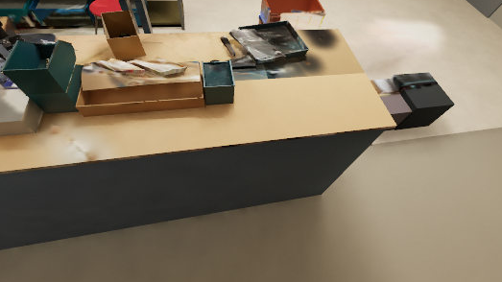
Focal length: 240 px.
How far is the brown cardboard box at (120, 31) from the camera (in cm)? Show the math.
Real span ≈ 23.5 cm
Edges: (113, 11), (130, 58)
Span in the image = sqrt((130 - 113)^2 + (58 - 11)^2) = 50 px
Distance = focal length * real span / span in the image = 240 * 23.5 / 50 = 112.8 cm
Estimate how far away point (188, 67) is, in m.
1.100
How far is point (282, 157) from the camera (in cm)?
120.8
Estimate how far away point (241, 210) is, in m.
1.832
